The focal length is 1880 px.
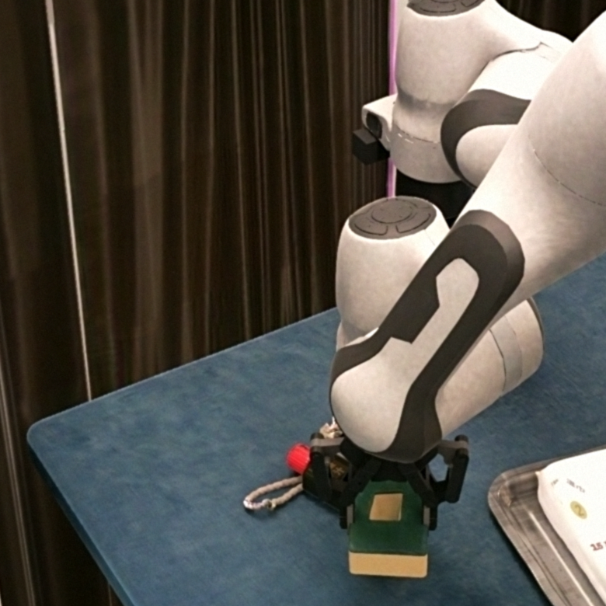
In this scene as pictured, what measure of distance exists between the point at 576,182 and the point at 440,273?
12.7 cm

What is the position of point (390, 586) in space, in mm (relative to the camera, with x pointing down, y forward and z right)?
(257, 1703, 79)

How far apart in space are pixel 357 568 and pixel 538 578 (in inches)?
6.66

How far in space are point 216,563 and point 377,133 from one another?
17.17 inches

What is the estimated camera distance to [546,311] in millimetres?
2010

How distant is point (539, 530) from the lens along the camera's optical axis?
69.03 inches

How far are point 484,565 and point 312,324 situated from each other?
0.39 meters

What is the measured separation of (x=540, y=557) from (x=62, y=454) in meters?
0.48

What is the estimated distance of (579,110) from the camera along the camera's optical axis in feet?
3.86

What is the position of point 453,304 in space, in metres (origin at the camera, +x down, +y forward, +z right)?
(0.001, 1.284, 0.103)

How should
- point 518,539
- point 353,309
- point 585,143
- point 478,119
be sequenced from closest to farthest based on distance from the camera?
point 585,143 → point 353,309 → point 478,119 → point 518,539

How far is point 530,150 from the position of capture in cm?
122.8

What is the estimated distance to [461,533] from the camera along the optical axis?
69.09 inches

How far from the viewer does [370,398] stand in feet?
4.48

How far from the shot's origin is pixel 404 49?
1692mm

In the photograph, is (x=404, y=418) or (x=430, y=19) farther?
(x=430, y=19)

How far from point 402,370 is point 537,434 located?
55.0 centimetres

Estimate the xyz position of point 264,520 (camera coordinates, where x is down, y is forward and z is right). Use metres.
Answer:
(0.205, 1.772, -0.036)

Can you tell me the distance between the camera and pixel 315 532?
1.76 m

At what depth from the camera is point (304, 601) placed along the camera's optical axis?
1691 mm

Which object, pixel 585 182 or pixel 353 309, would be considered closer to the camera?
pixel 585 182

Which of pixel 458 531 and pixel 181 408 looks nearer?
pixel 458 531

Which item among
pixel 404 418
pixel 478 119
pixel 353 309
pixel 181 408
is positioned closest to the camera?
pixel 404 418
